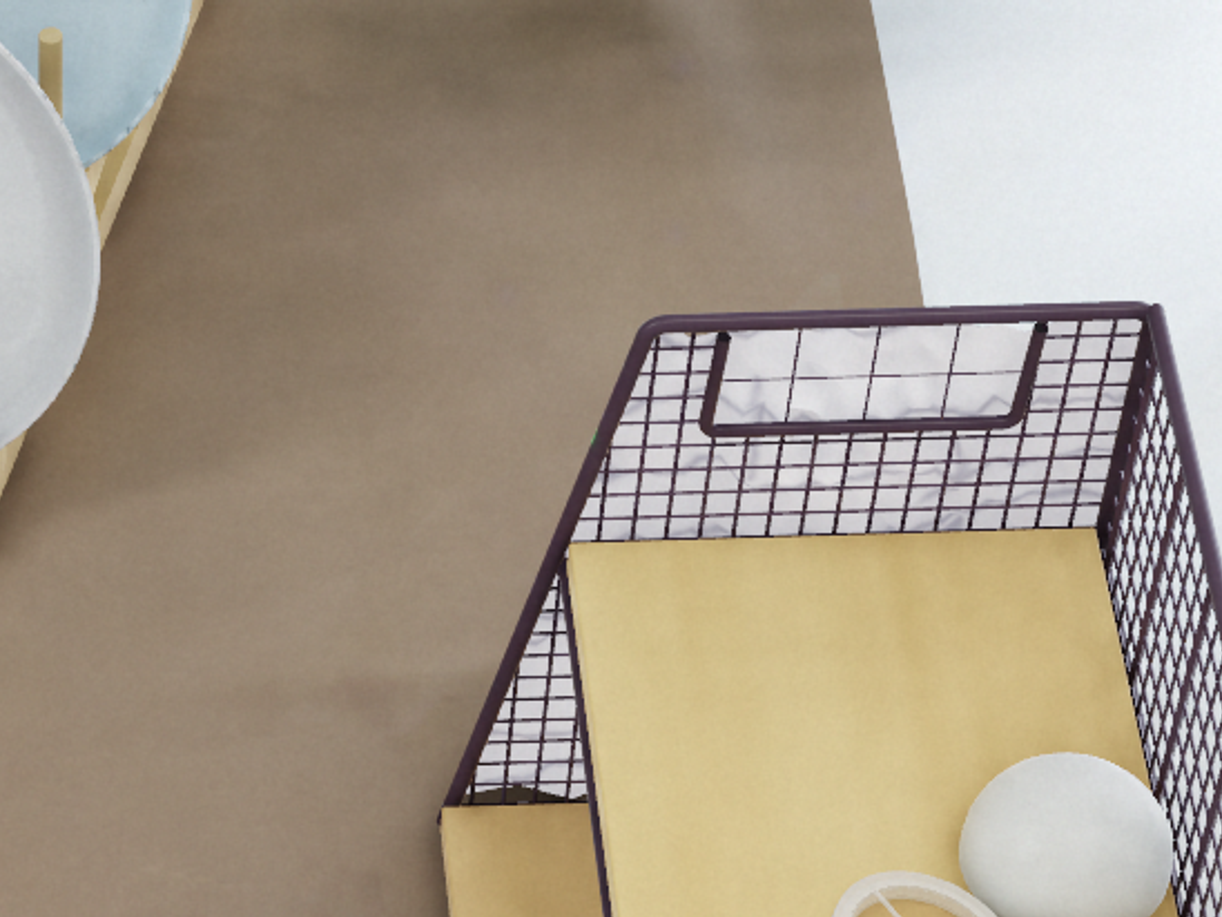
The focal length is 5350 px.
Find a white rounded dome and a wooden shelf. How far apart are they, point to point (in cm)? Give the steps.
White rounded dome: pixel (1058, 851), depth ≈ 150.5 cm
Wooden shelf: pixel (823, 621), depth ≈ 159.2 cm
Difference in the image plane ≈ 8.8 cm
Depth difference = 159.2 - 150.5 = 8.7 cm
Distance = √(difference in the image plane² + depth difference²) = √(8.8² + 8.7²) = 12.4 cm
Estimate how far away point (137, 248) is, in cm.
189.2
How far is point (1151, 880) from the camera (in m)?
1.512
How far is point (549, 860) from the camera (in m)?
1.697
